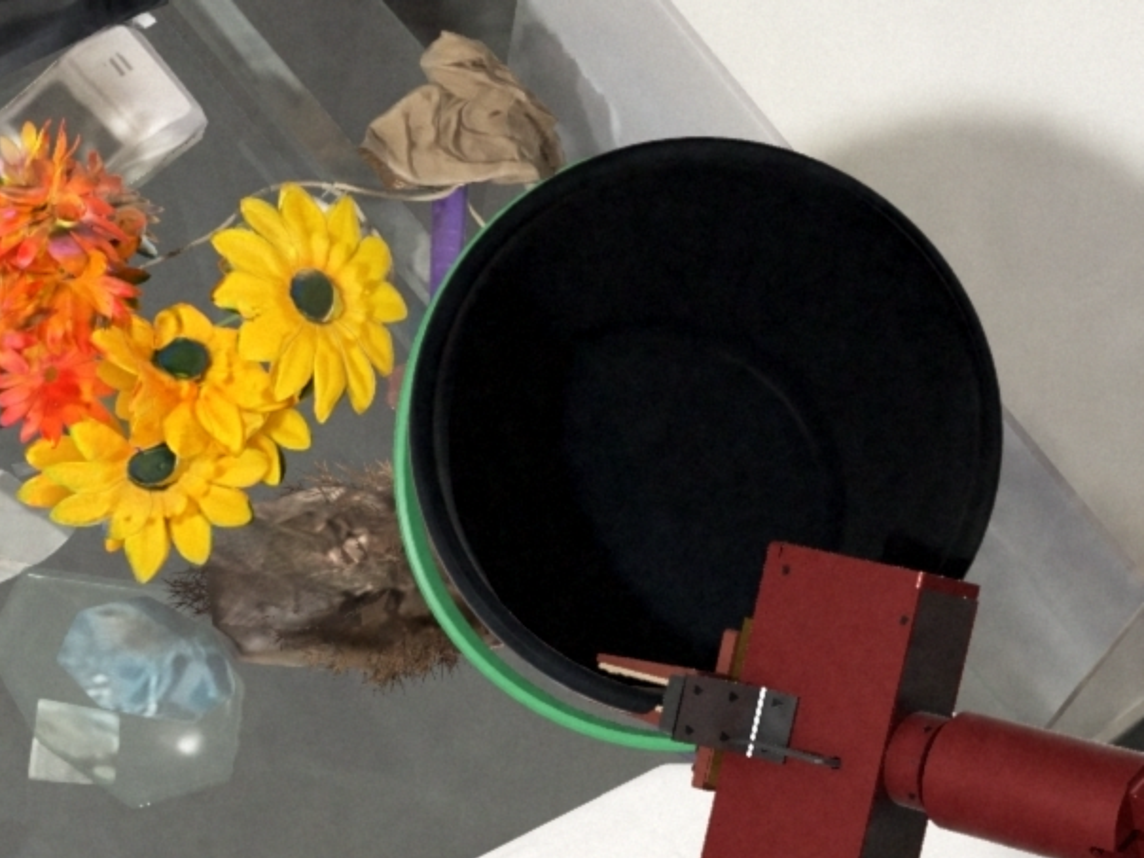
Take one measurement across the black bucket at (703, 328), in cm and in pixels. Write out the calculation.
Real size ≈ 27.4 cm
Opposite edges: (420, 590), (944, 258)
Size in pixels = √((944 − 420)² + (590 − 258)²) = 620 px
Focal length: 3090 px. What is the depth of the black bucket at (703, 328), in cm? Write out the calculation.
Distance = focal length × real size ÷ size in pixels = 3090 × 27.4 ÷ 620 = 136.6 cm
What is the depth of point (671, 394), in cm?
149.6
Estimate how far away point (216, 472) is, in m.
1.72
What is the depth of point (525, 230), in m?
1.29
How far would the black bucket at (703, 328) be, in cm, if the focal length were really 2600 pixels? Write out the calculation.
Distance = focal length × real size ÷ size in pixels = 2600 × 27.4 ÷ 620 = 114.9 cm
